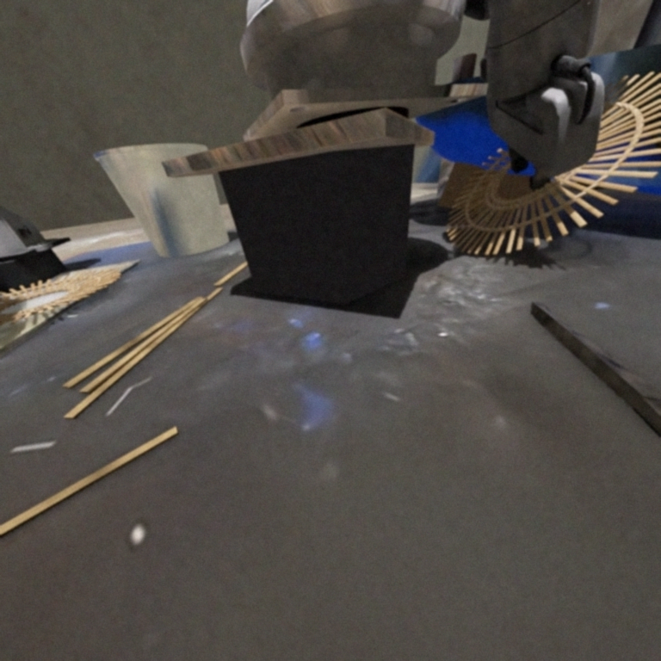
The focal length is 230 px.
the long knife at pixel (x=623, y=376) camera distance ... 148 mm
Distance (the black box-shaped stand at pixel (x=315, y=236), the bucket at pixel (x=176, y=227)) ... 498 mm
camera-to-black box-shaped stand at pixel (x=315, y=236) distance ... 258 mm
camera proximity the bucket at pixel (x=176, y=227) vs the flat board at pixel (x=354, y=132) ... The flat board
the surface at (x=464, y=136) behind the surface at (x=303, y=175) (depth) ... 345 mm
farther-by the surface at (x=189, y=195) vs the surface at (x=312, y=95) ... 355 mm
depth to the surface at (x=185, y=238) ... 587 mm
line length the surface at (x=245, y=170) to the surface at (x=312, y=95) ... 98 mm
